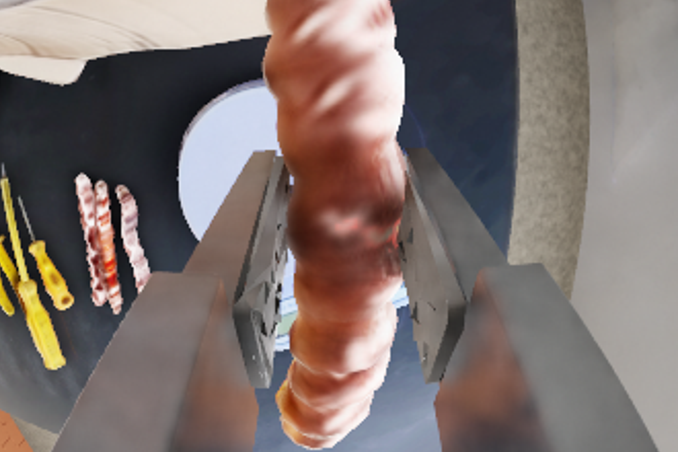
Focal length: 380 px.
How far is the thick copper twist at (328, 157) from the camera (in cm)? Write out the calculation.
Physical size ≈ 1.8 cm
Edge pixels: (283, 158), (402, 156)
Size in pixels = √((402 - 283)² + (158 - 156)²) = 119 px
Depth = focal length · physical size / size in pixels = 380 · 1.8 / 119 = 5.7 cm
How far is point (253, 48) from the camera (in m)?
0.276
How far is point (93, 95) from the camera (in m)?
0.289
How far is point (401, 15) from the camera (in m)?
0.265
